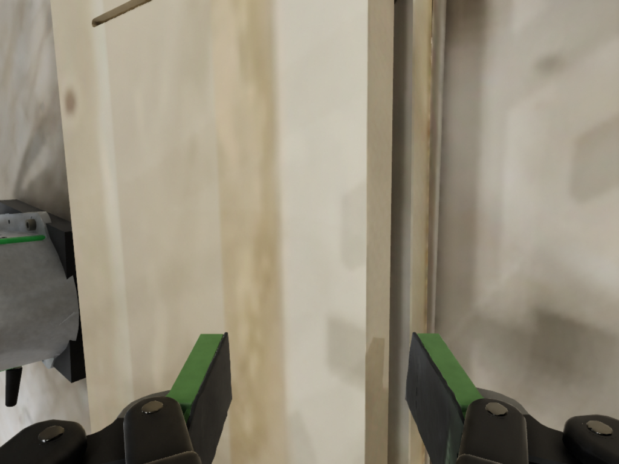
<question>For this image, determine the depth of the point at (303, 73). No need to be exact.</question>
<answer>16 cm</answer>
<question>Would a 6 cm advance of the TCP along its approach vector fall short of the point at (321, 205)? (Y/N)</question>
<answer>N</answer>
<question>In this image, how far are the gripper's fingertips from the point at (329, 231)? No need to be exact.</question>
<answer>5 cm</answer>
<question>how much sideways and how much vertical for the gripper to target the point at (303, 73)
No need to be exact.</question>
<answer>Left 1 cm / up 10 cm</answer>
